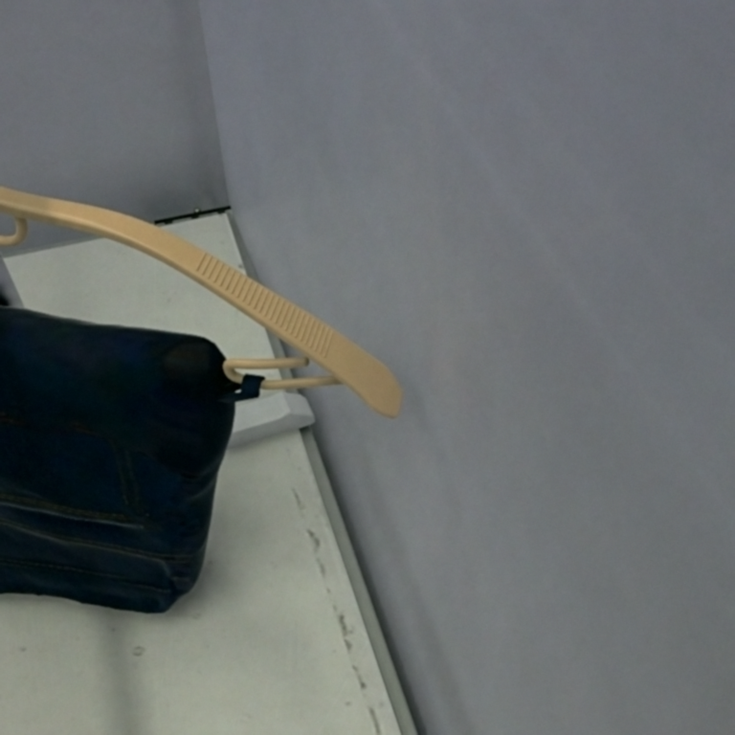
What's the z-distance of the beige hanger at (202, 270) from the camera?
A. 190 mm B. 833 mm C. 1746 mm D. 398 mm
D.
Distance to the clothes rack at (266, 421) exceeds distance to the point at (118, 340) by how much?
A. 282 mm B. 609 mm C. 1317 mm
A.
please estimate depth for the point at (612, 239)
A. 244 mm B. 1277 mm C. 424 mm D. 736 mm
A.
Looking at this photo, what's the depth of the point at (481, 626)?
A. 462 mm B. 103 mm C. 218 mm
A.
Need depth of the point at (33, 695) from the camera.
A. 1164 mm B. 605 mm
B.
